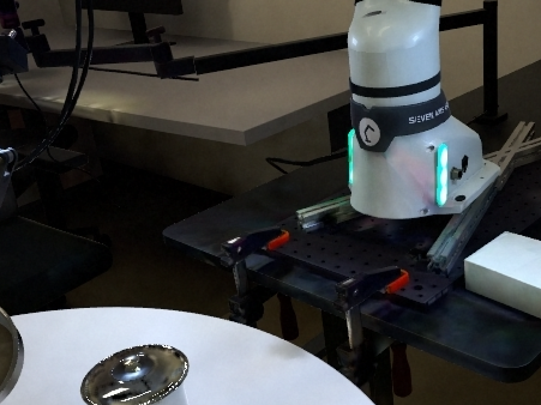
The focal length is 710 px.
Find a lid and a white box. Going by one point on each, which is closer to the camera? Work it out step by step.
Lid: pixel (156, 363), depth ≈ 63.5 cm
White box: pixel (536, 288), depth ≈ 74.4 cm
Depths: 63.5 < 74.4
Answer: lid
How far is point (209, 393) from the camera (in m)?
0.76
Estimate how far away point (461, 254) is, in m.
0.88
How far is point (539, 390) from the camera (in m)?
1.83
